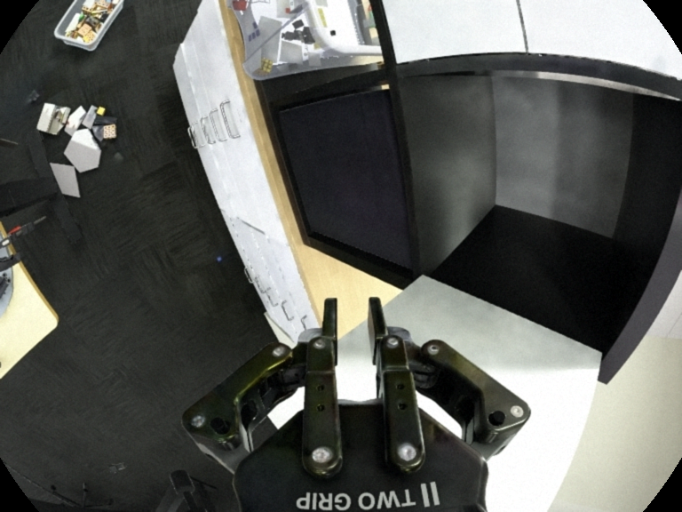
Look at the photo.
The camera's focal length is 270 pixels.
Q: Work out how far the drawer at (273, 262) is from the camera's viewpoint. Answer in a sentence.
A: The z-distance from the camera to the drawer at (273, 262) is 98.2 centimeters.
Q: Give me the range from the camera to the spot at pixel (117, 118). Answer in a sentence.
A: The spot at pixel (117, 118) appears at a camera distance of 87.2 centimeters.
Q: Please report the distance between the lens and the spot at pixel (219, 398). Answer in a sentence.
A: The depth of the spot at pixel (219, 398) is 8.6 centimeters.
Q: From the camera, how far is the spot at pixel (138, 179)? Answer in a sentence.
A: The distance between the lens and the spot at pixel (138, 179) is 105.1 centimeters.
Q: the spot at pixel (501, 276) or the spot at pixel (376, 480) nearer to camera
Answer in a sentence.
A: Of the spot at pixel (501, 276) and the spot at pixel (376, 480), nearest the camera position is the spot at pixel (376, 480).
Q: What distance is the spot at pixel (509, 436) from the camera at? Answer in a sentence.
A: The range from the camera to the spot at pixel (509, 436) is 7.2 centimeters.
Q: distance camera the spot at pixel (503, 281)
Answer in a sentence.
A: The spot at pixel (503, 281) appears at a camera distance of 42.3 centimeters.
